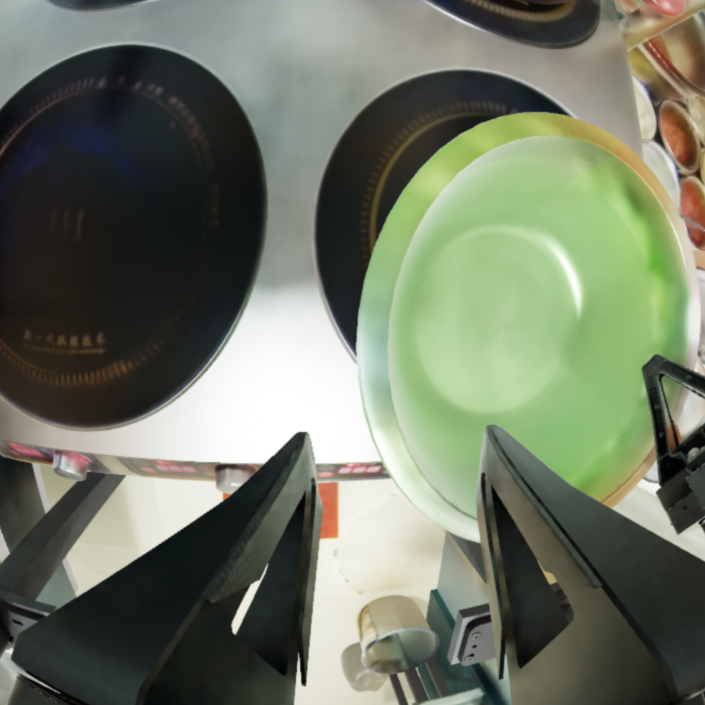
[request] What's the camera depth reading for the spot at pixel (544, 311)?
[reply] Roughly 9.2 in from the viewpoint.
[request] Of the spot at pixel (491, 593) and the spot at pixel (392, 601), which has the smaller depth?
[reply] The spot at pixel (491, 593) is nearer.
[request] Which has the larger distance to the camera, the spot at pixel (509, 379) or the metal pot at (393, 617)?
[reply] The metal pot at (393, 617).
